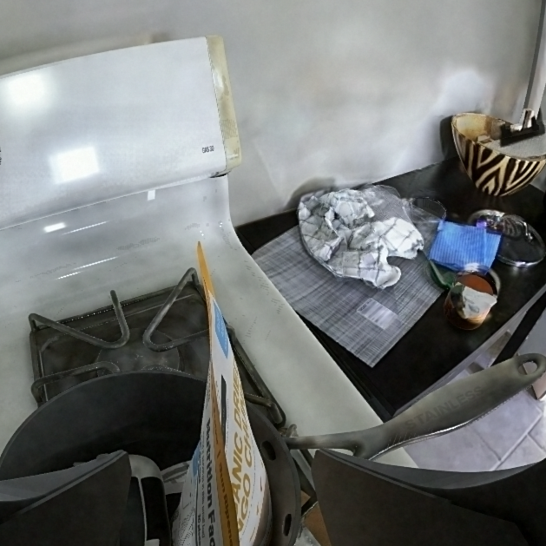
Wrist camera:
lens-to-mango pack at (234,492) distance = 0.132 m
the brush at (160,544) range from camera = 0.194 m
the spot at (347,486) depth estimate = 0.093 m
